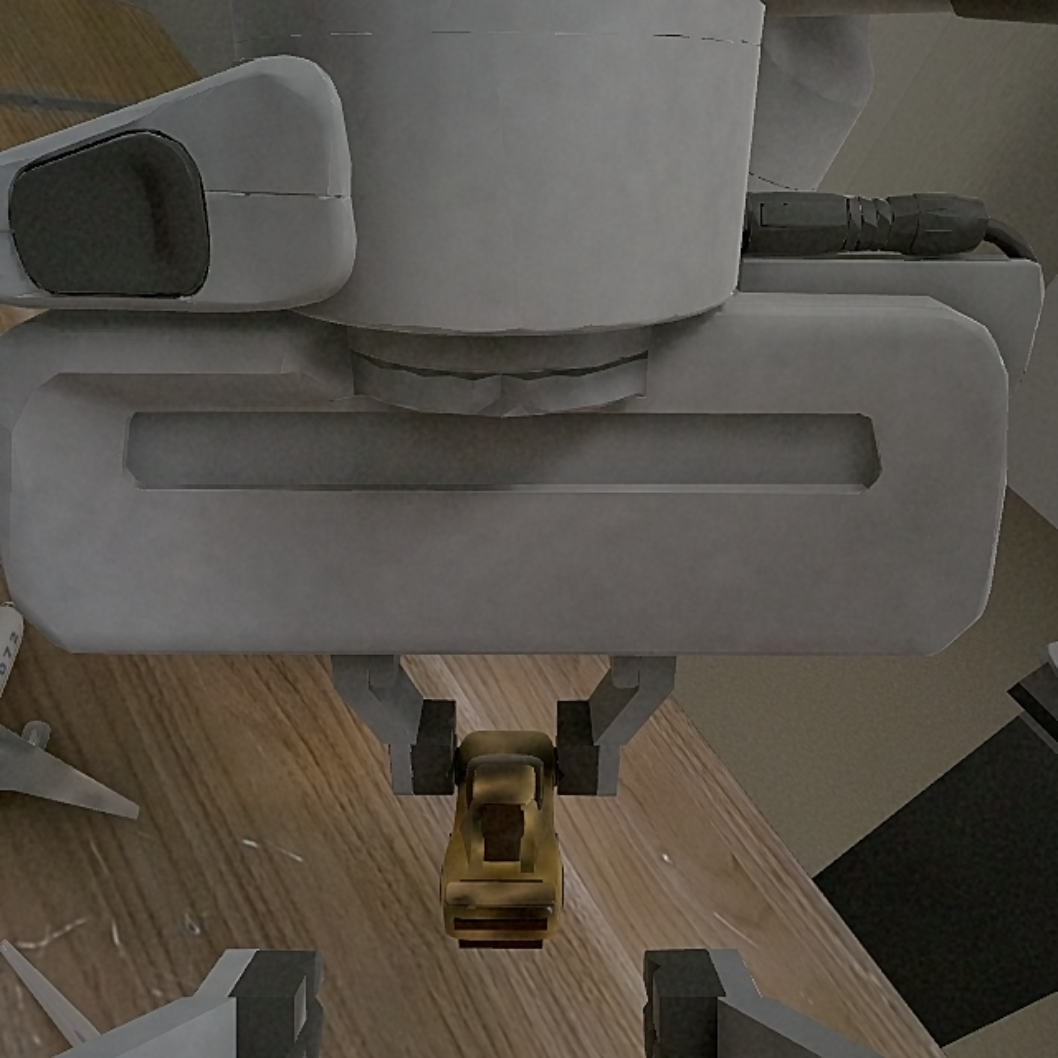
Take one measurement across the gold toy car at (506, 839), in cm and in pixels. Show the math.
Real size: about 2.3 cm
Edge pixels: (449, 839), (558, 839)
Apparent size = 558 - 449 = 109 px
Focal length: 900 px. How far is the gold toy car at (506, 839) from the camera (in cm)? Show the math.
Distance = focal length * real size / apparent size = 900 * 2.3 / 109 = 19.0 cm
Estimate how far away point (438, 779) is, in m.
0.213
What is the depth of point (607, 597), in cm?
18.1
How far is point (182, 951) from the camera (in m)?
0.307
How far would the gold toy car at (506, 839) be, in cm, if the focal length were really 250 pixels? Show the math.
Distance = focal length * real size / apparent size = 250 * 2.3 / 109 = 5.3 cm
